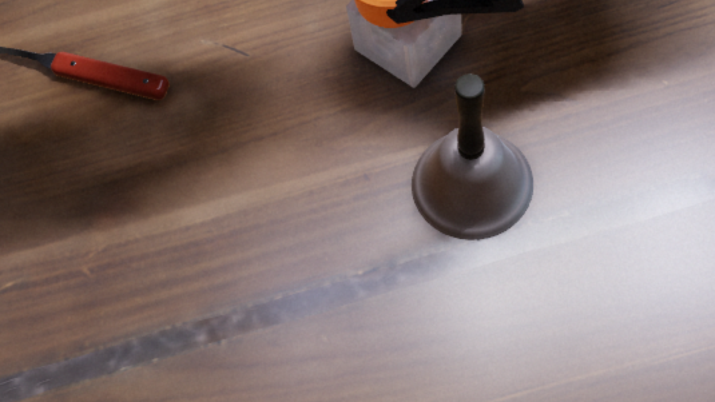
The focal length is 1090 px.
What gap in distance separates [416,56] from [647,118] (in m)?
0.156

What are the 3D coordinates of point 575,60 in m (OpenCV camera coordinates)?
(0.146, -0.094, 0.733)

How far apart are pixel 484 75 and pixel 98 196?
0.272 m

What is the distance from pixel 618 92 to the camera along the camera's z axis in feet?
2.362

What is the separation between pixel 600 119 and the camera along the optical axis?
2.339 ft

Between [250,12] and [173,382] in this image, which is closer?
[173,382]

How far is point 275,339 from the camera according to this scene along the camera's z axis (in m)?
0.674

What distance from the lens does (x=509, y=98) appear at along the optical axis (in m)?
0.727

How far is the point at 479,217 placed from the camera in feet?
2.223

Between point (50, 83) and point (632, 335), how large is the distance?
43.2 centimetres

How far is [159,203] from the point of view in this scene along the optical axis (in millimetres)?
722

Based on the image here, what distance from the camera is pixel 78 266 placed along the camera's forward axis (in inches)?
27.90

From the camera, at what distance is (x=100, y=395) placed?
670 mm

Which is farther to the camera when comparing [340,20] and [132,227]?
[340,20]

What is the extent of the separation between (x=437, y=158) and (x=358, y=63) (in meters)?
0.118

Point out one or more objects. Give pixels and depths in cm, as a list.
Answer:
- handbell (473, 172): 65.3 cm
- white block (416, 59): 71.8 cm
- fork (136, 84): 74.9 cm

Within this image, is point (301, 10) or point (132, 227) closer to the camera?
point (132, 227)

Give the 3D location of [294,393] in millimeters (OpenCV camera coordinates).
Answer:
(-38, 116, 658)
